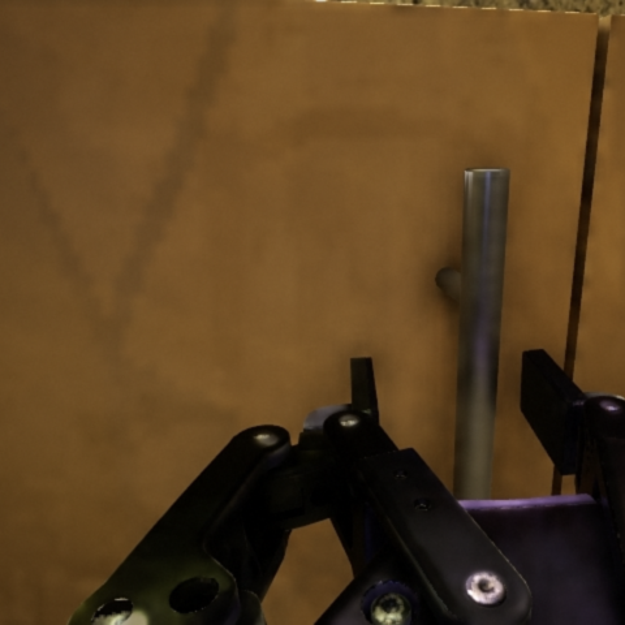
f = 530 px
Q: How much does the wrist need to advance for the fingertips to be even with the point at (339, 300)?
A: 10 millimeters.
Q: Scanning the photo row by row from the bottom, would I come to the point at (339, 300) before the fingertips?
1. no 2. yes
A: 1
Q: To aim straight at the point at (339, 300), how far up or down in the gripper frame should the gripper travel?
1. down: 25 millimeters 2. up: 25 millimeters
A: 2
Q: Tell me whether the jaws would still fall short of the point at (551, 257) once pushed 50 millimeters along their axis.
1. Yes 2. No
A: 2
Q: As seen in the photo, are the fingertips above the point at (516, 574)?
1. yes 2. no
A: 1
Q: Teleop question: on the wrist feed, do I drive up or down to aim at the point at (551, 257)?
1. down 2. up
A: 2
